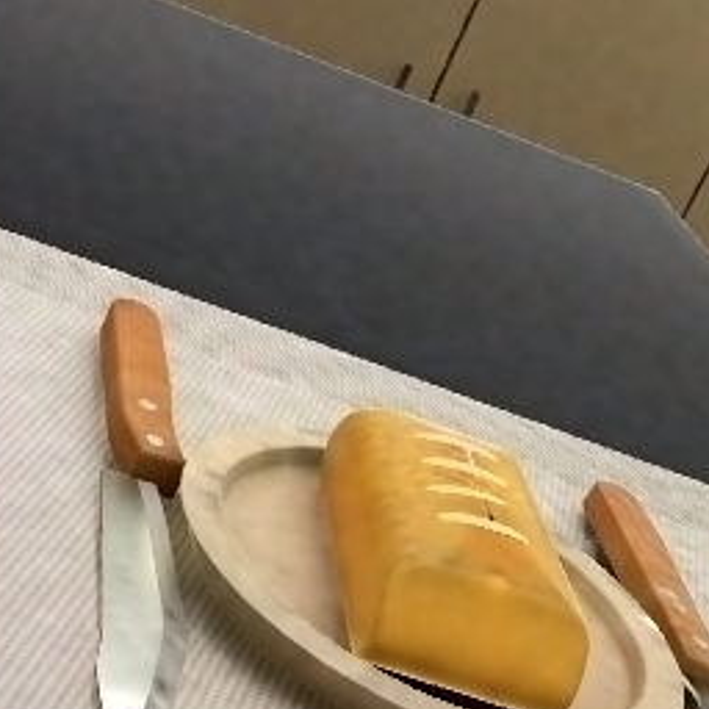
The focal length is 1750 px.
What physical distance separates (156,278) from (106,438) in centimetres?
13.1

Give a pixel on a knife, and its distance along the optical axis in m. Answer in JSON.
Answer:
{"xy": [137, 530], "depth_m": 0.400}

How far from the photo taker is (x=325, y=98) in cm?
89.8

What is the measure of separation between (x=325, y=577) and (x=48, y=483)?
0.07 m

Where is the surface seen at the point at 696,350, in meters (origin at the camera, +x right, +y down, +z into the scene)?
(0.145, -0.002, 0.759)

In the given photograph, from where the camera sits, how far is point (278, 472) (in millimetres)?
451

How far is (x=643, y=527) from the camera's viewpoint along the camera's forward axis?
51.0 centimetres

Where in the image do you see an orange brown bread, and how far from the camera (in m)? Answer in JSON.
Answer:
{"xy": [441, 566], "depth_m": 0.375}

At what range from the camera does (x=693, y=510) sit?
57.7cm

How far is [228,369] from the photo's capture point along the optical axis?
51.9 cm

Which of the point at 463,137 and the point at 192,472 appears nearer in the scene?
the point at 192,472

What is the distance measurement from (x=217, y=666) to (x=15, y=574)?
47 millimetres

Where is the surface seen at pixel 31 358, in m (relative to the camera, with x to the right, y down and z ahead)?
(-0.087, 0.001, 0.468)

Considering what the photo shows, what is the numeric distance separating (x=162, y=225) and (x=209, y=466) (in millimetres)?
209

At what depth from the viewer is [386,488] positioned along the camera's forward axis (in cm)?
40.4

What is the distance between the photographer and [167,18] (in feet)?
3.00

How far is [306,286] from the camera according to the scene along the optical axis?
62.1 cm

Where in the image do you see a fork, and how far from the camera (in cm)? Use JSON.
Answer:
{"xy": [663, 594], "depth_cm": 47.1}

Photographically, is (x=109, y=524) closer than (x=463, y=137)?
Yes
